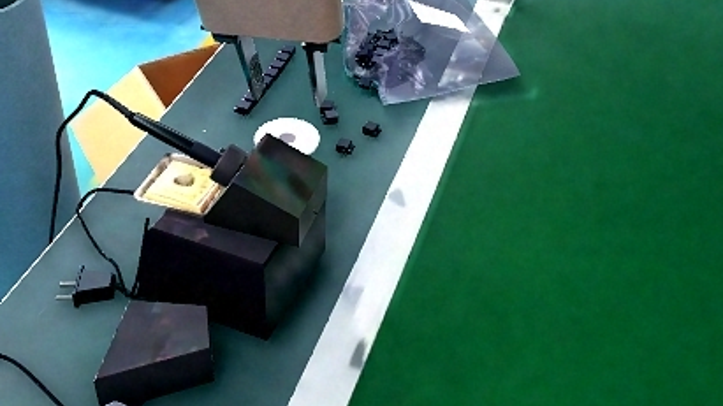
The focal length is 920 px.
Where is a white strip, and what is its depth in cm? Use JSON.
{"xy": [331, 369], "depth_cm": 83.7}
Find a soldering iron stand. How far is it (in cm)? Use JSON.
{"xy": [262, 187], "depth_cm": 79.7}
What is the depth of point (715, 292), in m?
0.96
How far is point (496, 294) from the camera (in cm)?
93.3
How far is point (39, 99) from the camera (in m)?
1.28
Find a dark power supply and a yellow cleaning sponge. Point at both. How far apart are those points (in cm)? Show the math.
Dark power supply: at (182, 352), depth: about 78.5 cm
Yellow cleaning sponge: at (187, 183), depth: about 85.1 cm
Difference in the image plane: about 14.0 cm
Depth difference = 85.1 - 78.5 = 6.6 cm
Straight-line distance = sqrt(difference in the image plane^2 + depth difference^2) = sqrt(14.0^2 + 6.6^2) = 15.5 cm
